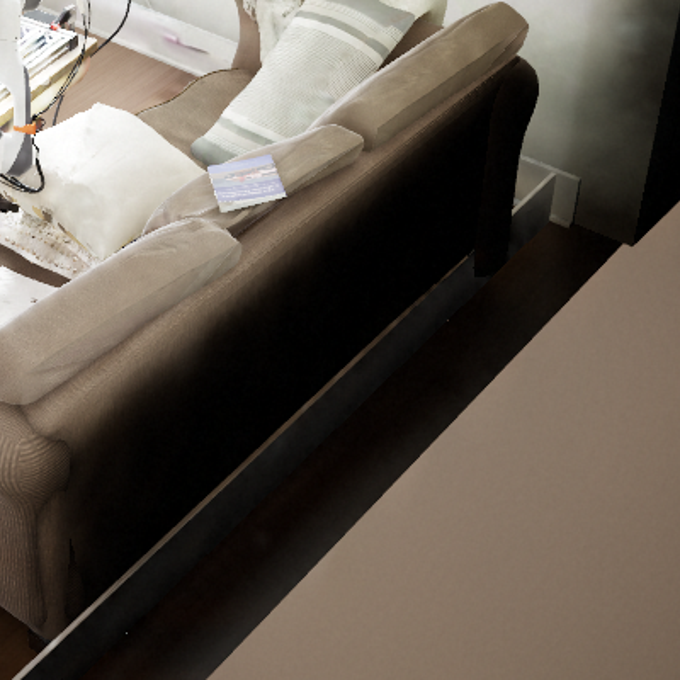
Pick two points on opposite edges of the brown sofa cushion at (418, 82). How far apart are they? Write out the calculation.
Actual size ≈ 16.0 cm
Opposite edges: (401, 56), (436, 107)
Size in the image = √((436 − 401)² + (107 − 56)²) = 62 px
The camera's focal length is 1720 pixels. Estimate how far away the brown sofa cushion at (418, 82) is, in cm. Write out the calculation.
Distance = focal length × actual size / size in the image = 1720 × 16.0 / 62 = 443.9 cm
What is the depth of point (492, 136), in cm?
461.6
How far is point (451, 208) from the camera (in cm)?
461.9
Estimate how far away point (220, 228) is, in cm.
382.2
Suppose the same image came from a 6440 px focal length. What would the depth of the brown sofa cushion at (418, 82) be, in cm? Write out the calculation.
Distance = focal length × actual size / size in the image = 6440 × 16.0 / 62 = 1661.9 cm
